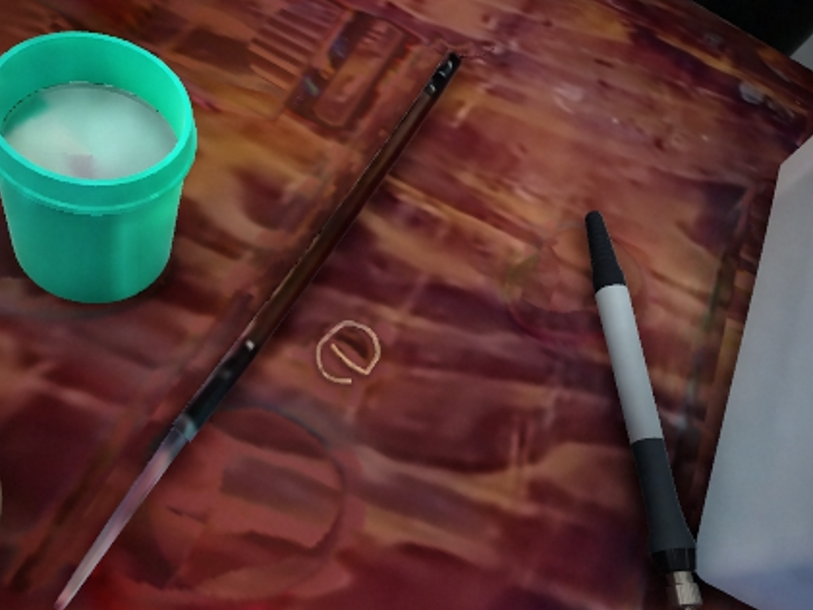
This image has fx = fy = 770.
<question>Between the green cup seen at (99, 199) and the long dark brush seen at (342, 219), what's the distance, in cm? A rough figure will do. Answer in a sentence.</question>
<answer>Taking depth into account, the green cup seen at (99, 199) and the long dark brush seen at (342, 219) are 12 cm apart.</answer>
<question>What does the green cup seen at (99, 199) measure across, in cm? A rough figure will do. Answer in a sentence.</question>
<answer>The physical width of the green cup seen at (99, 199) comes out to 6 cm.</answer>
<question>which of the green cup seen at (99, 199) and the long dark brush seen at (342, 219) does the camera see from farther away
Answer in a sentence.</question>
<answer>Between the long dark brush seen at (342, 219) and the green cup seen at (99, 199), the one that lies farther from the camera is the long dark brush.</answer>
